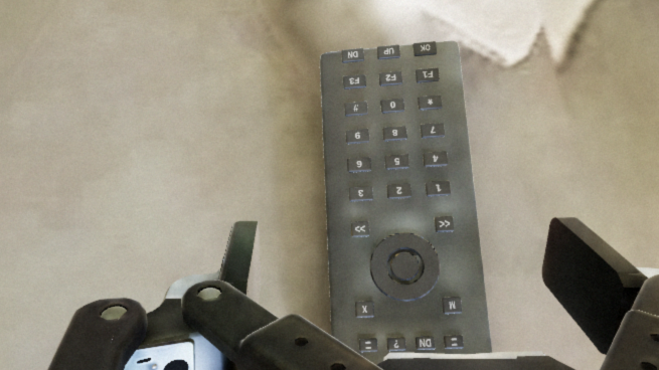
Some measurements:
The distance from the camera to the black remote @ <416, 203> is 0.196 m.
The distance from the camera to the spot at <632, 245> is 0.239 m.
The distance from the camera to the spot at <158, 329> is 0.108 m.
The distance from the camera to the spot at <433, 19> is 0.269 m.
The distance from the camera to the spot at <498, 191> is 0.240 m.
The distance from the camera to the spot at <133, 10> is 0.258 m.
